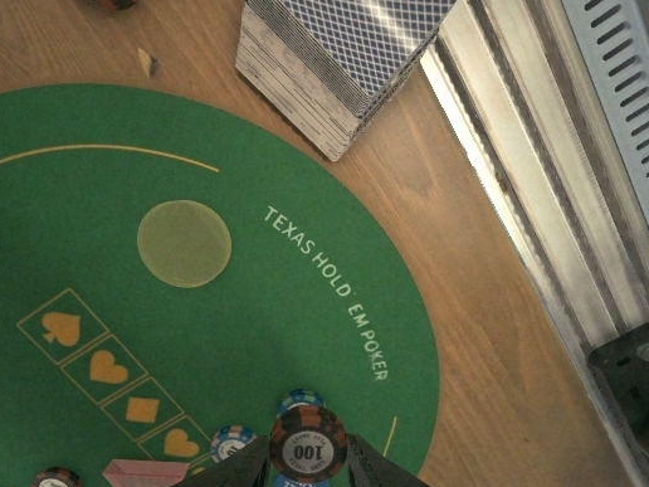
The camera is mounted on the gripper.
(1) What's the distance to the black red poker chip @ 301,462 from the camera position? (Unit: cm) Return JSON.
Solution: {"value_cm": 12.6}
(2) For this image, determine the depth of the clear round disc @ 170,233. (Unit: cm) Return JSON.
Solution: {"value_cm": 16.0}
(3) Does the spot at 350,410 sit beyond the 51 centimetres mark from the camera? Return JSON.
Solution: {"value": false}
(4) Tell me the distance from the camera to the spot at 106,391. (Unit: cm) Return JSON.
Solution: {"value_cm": 19.8}
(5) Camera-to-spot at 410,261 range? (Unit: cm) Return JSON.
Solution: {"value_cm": 18.5}
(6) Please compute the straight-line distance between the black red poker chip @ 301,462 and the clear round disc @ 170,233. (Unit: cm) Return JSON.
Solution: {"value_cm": 15.2}
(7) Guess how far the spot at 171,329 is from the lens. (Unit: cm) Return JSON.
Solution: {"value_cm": 18.7}
